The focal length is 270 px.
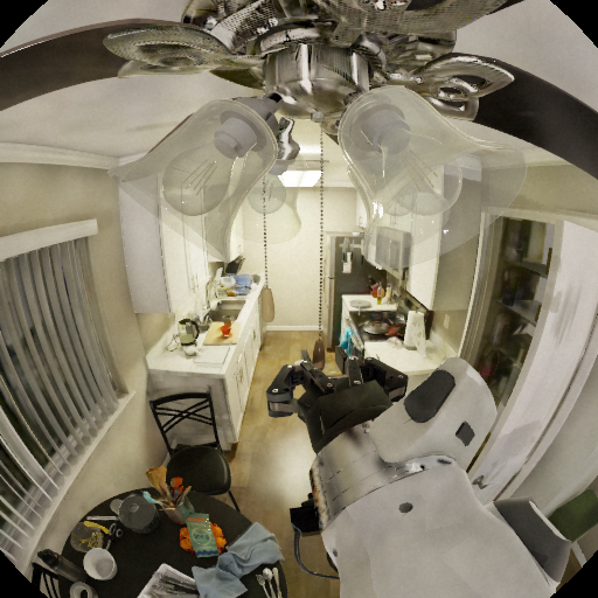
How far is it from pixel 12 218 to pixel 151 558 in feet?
5.045

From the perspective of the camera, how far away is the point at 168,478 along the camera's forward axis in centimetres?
132.4

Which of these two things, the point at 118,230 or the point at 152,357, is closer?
the point at 118,230

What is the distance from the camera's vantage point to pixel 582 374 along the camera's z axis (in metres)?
0.652

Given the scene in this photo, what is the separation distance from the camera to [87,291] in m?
1.269

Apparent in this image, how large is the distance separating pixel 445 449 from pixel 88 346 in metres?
1.692

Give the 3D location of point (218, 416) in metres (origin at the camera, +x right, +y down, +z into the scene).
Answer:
(-0.648, 0.951, 1.973)

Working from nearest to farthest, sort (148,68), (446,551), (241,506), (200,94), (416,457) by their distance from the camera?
(446,551) < (416,457) < (148,68) < (200,94) < (241,506)

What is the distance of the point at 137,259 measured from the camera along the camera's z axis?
1.550 meters

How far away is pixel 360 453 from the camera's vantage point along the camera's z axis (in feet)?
0.394

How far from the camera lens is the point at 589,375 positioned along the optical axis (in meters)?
0.618

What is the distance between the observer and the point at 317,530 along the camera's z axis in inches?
6.18

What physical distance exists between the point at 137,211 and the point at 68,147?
2.190ft

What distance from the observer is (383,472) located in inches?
4.06

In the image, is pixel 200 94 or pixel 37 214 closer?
pixel 200 94

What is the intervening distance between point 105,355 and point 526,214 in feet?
8.635

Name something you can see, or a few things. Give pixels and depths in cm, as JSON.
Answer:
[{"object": "black chair", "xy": [197, 467], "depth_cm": 144.5}, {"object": "ceiling fan blades", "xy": [178, 41], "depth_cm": 11.8}, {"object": "vertical blinds", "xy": [54, 237], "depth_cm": 84.4}, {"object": "blue towel", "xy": [264, 549], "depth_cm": 75.7}]

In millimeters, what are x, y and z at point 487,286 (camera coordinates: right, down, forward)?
(1274, -83, 1508)
